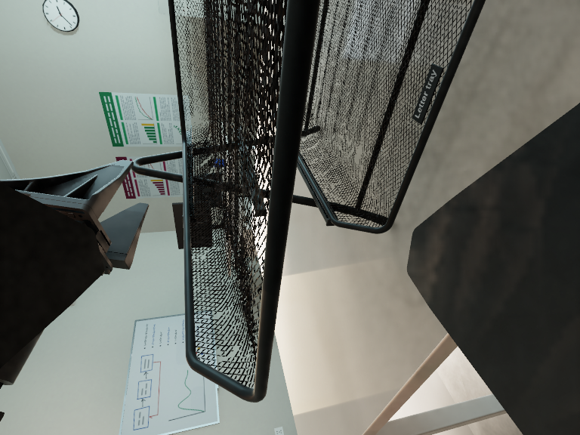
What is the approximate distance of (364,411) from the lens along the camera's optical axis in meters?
0.437

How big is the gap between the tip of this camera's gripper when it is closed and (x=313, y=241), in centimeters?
53.0

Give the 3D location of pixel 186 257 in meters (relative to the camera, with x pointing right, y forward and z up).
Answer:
(-0.080, 0.239, -0.031)

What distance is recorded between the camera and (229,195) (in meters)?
0.204

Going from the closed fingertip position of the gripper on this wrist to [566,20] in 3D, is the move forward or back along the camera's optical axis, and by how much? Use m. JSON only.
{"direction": "forward", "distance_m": 0.097}

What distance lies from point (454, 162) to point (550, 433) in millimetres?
252

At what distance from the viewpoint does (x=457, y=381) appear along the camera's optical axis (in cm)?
125.4

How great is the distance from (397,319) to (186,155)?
308mm

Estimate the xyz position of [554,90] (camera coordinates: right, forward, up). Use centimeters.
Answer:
(15.3, 18.0, 7.4)

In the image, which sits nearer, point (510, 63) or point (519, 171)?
point (519, 171)

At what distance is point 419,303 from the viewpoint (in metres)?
0.308

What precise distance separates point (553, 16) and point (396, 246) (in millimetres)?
221

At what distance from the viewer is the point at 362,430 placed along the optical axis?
1.469ft

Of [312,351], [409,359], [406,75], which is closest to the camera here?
[406,75]

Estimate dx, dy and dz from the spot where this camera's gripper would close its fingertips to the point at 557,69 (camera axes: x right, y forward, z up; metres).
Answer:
(0.162, 0.103, 0.092)

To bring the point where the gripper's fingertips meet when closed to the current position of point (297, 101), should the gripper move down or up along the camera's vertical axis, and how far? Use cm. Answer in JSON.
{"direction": "up", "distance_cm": 3.1}

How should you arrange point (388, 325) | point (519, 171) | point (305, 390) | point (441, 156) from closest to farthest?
point (519, 171), point (441, 156), point (388, 325), point (305, 390)

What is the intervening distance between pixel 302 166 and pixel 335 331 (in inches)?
11.63

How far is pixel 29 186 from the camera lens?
273 mm

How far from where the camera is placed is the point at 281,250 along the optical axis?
8.9cm

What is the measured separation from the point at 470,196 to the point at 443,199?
24.2 cm

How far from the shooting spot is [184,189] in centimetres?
31.3

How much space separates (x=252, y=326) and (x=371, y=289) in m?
0.280

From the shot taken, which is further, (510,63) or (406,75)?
(406,75)

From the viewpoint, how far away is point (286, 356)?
34.75 inches

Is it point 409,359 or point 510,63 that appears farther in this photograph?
point 409,359

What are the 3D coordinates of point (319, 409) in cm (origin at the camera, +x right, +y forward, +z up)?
(5.9, 63.1, -39.0)
